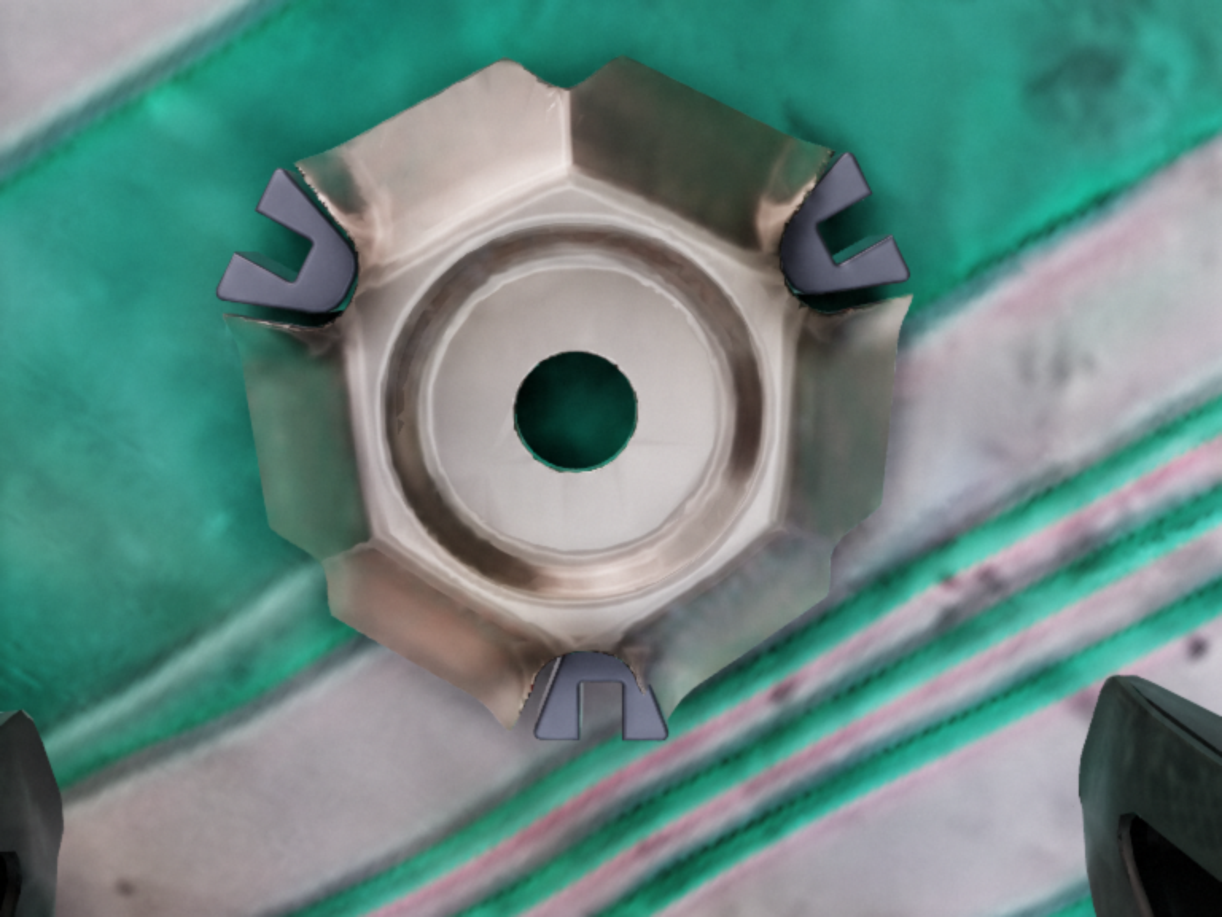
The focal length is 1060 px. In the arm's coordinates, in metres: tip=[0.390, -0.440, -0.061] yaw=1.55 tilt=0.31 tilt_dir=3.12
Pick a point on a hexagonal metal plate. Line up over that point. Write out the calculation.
Hexagonal metal plate: pixel (560, 257)
Where the gripper would land: (568, 618)
Error right in the picture ≈ 0.000 m
Error up in the picture ≈ 0.045 m
Picture right, in the arm's axes = (cos(yaw), sin(yaw)) = (cos(1.55), sin(1.55)) = (0.021, 1.000)
Picture up, in the arm's axes = (-sin(yaw), cos(yaw)) = (-1.000, 0.021)
Move = error right * picture right + error up * picture up = 0.000 * (0.021, 1.000) + 0.045 * (-1.000, 0.021) = (-0.045, 0.001) m
Target = tip + move = (0.390, -0.440) + (-0.045, 0.001) = (0.345, -0.439) m
Length of the move = sqrt((-0.045)^2 + 0.001^2) = 0.045 m
Lined up before moving (within 0.02 m)? 0.045 >= 0.02, so no
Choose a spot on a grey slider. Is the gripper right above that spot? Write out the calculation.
Grey slider: pixel (562, 720)
Where the gripper would land: (568, 618)
Error right in the picture ≈ -0.002 m
Error up in the picture ≈ -0.015 m
Picture right, in the arm's axes = (cos(yaw), sin(yaw)) = (cos(1.55), sin(1.55)) = (0.021, 1.000)
Picture up, in the arm's axes = (-sin(yaw), cos(yaw)) = (-1.000, 0.021)
Move = error right * picture right + error up * picture up = -0.002 * (0.021, 1.000) + (-0.015) * (-1.000, 0.021) = (0.015, -0.002) m
Target = tip + move = (0.390, -0.440) + (0.015, -0.002) = (0.405, -0.442) m
Length of the move = sqrt(0.015^2 + (-0.002)^2) = 0.015 m
Lined up (within 0.02 m)? 0.015 < 0.02, so yes
